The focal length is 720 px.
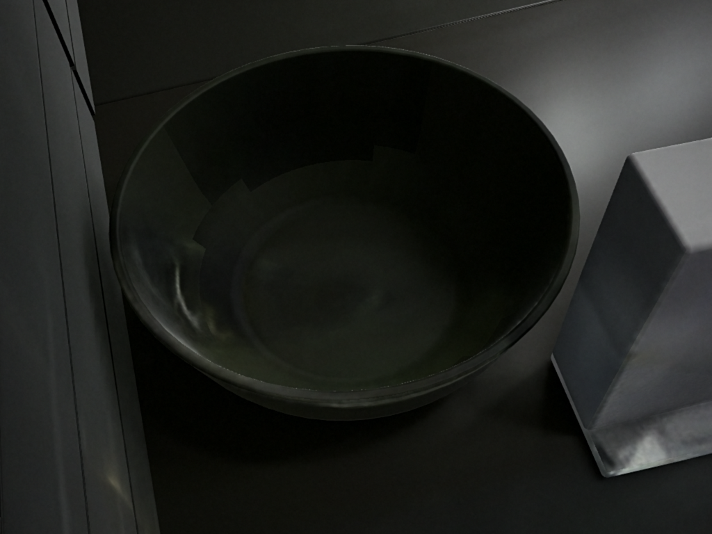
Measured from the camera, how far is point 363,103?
1.031ft

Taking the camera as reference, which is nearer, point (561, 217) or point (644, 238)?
point (644, 238)

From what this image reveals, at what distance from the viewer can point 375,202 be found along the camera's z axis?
326 millimetres

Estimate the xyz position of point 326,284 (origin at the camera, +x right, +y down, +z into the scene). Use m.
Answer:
(-0.012, 0.007, 0.301)

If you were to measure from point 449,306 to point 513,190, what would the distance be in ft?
0.174

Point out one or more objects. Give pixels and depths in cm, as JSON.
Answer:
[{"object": "dark green bowl", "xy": [279, 186], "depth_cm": 32.2}]

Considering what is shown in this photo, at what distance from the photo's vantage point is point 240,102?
11.81 inches

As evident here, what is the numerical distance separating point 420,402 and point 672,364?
0.079m

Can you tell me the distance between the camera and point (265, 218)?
0.319 metres

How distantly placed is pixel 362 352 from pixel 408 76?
0.116 meters

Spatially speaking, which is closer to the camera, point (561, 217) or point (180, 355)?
point (180, 355)

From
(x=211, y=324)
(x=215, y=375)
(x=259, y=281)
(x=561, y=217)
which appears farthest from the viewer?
(x=259, y=281)

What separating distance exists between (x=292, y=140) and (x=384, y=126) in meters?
0.041

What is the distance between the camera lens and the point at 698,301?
0.195m

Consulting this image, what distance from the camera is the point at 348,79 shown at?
308 millimetres

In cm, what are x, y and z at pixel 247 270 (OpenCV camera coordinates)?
(-4.6, 0.1, 30.6)

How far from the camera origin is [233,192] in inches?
12.27

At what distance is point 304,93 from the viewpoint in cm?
31.0
